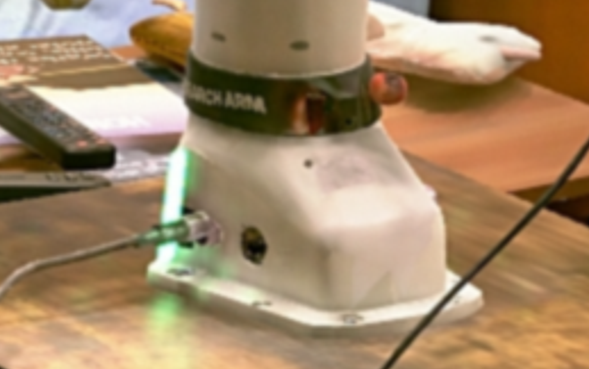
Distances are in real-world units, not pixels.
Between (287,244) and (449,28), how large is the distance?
941 mm

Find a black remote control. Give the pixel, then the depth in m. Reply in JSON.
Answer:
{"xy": [21, 121], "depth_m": 3.586}

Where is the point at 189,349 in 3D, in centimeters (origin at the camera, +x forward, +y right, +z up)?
(288.6, -6.4, -10.0)

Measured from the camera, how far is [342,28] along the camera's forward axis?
9.750 ft

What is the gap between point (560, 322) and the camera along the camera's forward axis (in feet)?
9.737

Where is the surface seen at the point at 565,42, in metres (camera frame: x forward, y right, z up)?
(4.464, 0.254, 0.133)

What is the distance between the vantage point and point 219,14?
2.969m

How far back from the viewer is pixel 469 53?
12.475 ft

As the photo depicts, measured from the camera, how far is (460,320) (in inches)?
116.69

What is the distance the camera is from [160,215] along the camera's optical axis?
3.151m

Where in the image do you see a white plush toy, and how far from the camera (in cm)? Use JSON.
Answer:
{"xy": [460, 42], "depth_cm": 382.2}

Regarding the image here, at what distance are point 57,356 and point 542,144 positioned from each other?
0.946 m

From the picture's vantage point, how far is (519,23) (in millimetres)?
4439

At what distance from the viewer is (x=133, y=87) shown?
375.2 cm

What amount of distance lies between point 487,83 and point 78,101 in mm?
343

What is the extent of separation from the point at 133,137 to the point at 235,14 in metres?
0.678
